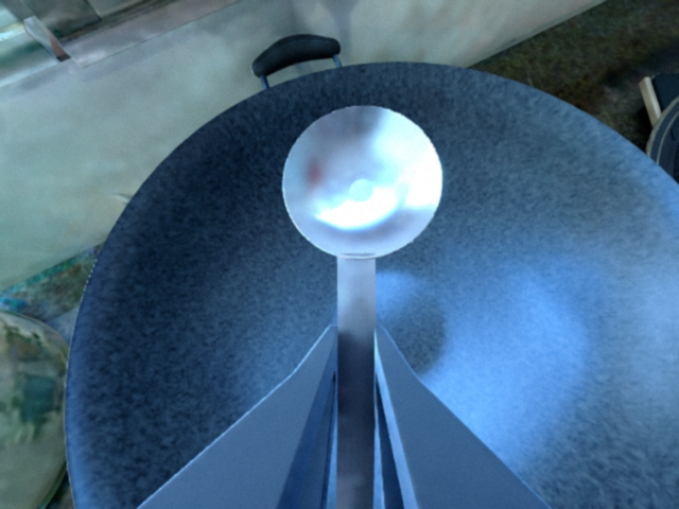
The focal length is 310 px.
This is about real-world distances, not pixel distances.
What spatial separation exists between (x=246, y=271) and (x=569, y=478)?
0.818 ft

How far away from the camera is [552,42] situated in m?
0.425

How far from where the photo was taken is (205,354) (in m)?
0.216

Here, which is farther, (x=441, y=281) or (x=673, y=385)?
(x=441, y=281)

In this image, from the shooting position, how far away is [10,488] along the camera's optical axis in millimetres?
237

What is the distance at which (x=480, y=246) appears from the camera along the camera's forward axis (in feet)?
0.861

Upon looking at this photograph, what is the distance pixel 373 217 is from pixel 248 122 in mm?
167

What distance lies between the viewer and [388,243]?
0.351ft

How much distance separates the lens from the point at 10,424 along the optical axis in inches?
9.34

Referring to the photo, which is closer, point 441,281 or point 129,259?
point 129,259

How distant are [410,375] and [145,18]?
26.8 cm

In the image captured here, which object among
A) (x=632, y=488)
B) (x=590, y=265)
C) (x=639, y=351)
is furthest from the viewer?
(x=590, y=265)

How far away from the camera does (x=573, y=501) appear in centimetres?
17.6

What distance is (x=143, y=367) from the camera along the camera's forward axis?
187 mm

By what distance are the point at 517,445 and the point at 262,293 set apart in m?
0.206

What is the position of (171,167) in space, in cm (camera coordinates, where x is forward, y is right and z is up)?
(21.2, -11.4, 5.9)

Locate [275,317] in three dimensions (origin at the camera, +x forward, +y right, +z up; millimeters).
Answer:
(247, -51, -50)

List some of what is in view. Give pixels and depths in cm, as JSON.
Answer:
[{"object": "steel ladle", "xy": [337, 196], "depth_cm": 11.7}]
